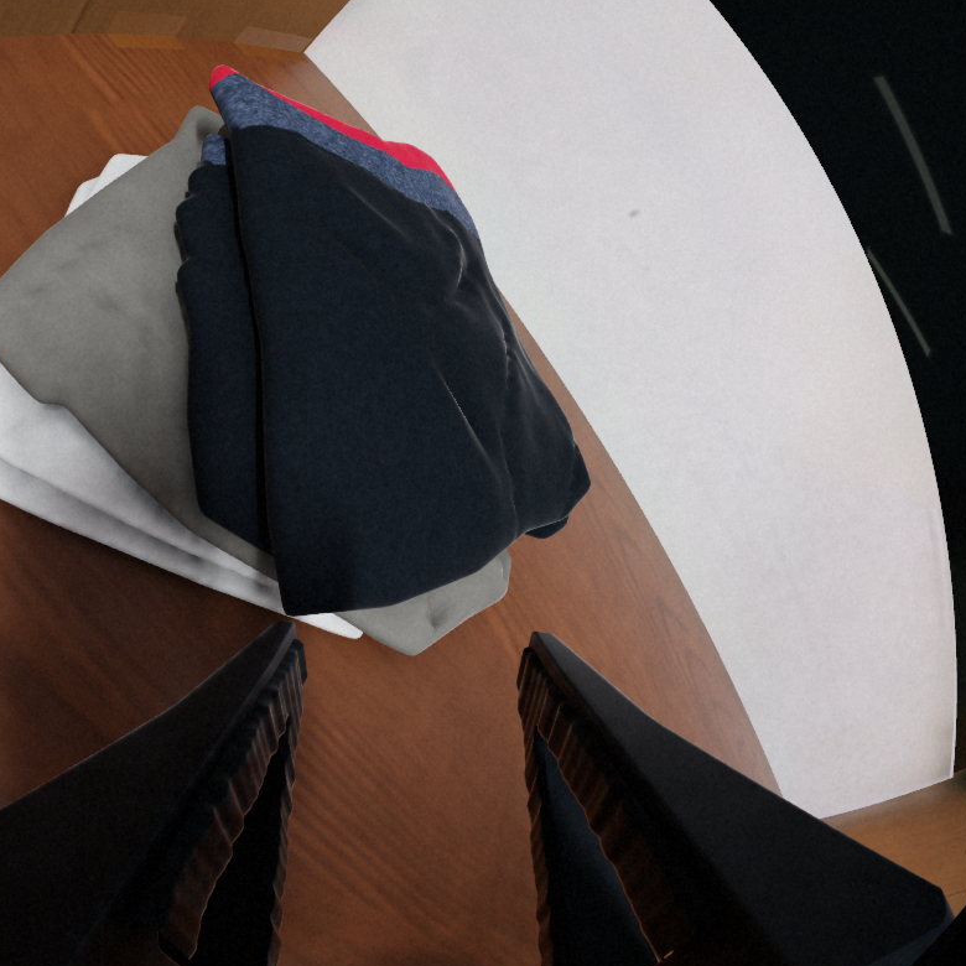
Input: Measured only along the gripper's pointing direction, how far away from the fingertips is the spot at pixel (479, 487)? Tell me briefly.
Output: Around 12.3 centimeters forward.
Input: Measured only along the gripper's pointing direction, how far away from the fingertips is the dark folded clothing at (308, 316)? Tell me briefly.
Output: Around 12.3 centimeters forward.
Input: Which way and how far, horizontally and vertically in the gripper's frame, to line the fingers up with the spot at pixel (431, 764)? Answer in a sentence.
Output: You'd move 1.0 centimeters right and 17.6 centimeters down.
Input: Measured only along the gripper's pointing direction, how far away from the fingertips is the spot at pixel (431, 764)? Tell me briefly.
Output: Around 9.5 centimeters forward.
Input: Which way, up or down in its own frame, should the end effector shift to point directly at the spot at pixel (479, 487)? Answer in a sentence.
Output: Move the gripper down.
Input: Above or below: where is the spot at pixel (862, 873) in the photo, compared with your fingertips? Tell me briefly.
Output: In the photo, the spot at pixel (862, 873) is below the fingertips.
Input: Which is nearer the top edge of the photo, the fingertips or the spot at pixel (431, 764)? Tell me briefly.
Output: The fingertips are nearer the top of the photo than the spot at pixel (431, 764).
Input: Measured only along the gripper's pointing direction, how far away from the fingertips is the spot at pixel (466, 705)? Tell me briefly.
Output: Around 13.6 centimeters forward.
